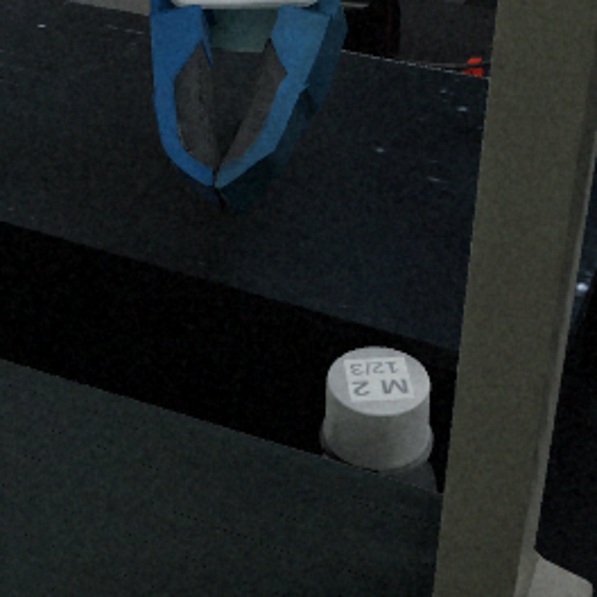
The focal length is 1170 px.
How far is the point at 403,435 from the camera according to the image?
451 millimetres

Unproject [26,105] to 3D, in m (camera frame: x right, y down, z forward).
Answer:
(-0.158, -0.112, 0.663)

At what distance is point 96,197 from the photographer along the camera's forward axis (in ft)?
1.909

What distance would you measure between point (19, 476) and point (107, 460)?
3.2 cm

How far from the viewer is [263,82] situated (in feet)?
1.571

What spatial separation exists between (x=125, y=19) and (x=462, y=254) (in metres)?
0.334

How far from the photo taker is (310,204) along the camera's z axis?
1.892 feet

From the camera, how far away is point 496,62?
0.843 feet

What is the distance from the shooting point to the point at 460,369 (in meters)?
0.308

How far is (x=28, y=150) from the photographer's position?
62.0cm

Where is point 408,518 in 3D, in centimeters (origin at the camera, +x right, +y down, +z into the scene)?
(3.7, 7.4, 41.3)

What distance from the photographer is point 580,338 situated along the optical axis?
0.723 metres

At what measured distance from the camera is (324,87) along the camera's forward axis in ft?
1.632

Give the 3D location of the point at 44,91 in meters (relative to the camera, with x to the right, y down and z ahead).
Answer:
(-0.151, -0.122, 0.676)

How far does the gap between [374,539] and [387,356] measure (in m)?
0.086
